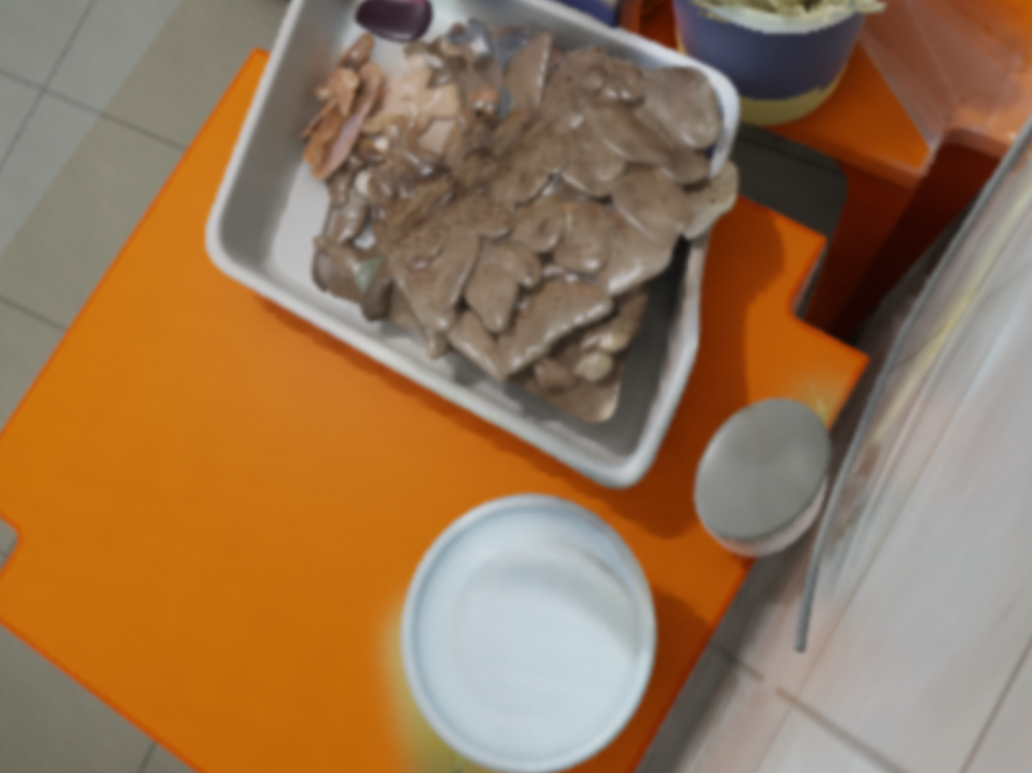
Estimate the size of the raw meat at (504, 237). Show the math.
Actual size ≈ 30.3 cm
Opposite edges: (436, 359), (607, 56)
Size in pixels = √((607 − 436)² + (359 − 56)²) = 348 px
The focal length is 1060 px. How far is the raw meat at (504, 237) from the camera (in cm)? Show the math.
Distance = focal length × actual size / size in pixels = 1060 × 30.3 / 348 = 92.3 cm
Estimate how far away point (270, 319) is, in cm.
102.0
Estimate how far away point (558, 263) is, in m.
0.886
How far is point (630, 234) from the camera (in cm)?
87.4
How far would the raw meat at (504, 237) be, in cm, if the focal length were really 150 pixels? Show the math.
Distance = focal length × actual size / size in pixels = 150 × 30.3 / 348 = 13.1 cm
